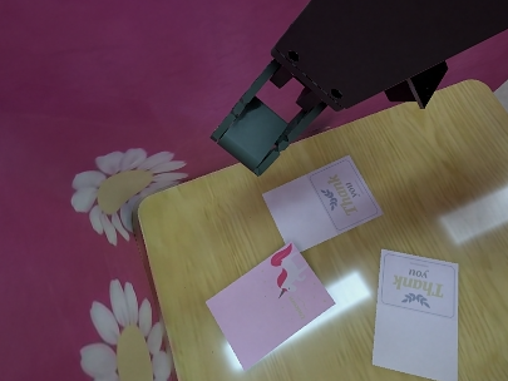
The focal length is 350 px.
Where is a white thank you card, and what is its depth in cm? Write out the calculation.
Location: (319, 212)
Endpoints: (276, 225), (366, 184)
Apparent size = √((366 - 276)² + (225 - 184)²) = 99 px
True size ≈ 14.0 cm
Depth = focal length × true size / apparent size = 350 × 14.0 / 99 = 49.5 cm
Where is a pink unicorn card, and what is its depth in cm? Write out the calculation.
Location: (261, 292)
Endpoints: (224, 336), (314, 273)
Apparent size = √((314 - 224)² + (336 - 273)²) = 110 px
True size ≈ 14.0 cm
Depth = focal length × true size / apparent size = 350 × 14.0 / 110 = 44.5 cm
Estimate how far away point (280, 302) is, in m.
0.457
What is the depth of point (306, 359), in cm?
43.3
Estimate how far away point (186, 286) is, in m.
0.477
